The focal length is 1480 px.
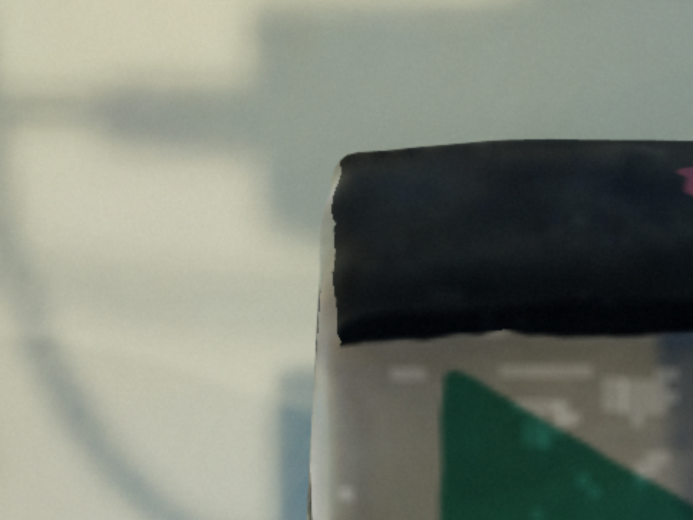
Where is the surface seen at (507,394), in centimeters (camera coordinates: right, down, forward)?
(1.3, 1.1, 12.0)

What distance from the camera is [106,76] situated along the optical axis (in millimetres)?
289

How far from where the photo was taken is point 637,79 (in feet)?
0.935

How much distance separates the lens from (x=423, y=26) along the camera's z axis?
0.284 metres

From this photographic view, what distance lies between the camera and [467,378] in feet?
0.395

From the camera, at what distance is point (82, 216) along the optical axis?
29.6 centimetres

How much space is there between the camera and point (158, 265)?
0.978ft

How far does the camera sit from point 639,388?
0.119 m

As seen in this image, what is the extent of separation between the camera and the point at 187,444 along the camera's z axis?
0.308 meters

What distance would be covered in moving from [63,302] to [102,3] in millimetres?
60

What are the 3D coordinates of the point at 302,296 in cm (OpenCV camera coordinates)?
(-0.9, 0.7, 29.9)

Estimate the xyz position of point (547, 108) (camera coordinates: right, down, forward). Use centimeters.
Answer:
(3.9, -2.9, 28.7)

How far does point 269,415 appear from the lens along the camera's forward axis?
0.305 meters
